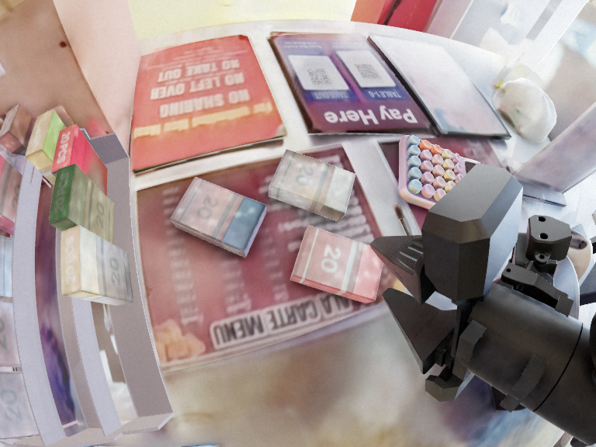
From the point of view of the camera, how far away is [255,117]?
1.119 feet

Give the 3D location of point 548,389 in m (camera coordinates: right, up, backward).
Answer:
(0.120, -0.080, -0.071)

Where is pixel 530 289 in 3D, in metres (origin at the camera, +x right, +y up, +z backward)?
(0.134, -0.038, -0.111)

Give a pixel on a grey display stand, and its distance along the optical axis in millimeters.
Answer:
(102,421), 134 millimeters

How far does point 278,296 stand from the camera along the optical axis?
26.2 centimetres

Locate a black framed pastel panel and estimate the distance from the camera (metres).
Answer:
(461, 109), 0.423 metres

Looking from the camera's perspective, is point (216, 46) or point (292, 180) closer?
point (292, 180)

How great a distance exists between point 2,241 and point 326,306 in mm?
323

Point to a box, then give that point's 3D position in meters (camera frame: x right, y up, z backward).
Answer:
(85,268), at (-0.167, -0.036, -0.165)

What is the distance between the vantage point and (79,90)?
18.4cm

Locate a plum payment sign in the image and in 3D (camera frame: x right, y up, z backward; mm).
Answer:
[336,85], at (62, 221, -393)

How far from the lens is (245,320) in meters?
0.248

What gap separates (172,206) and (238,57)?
0.288 meters

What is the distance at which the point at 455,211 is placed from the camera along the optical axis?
3.67 inches

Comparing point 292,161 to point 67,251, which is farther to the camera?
point 292,161

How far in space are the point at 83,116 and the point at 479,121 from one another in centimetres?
63.5

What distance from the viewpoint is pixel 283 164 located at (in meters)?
0.293

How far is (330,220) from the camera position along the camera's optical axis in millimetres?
302

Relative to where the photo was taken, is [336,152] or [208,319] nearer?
[208,319]

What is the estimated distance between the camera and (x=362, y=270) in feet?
0.849

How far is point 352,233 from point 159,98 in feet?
1.103
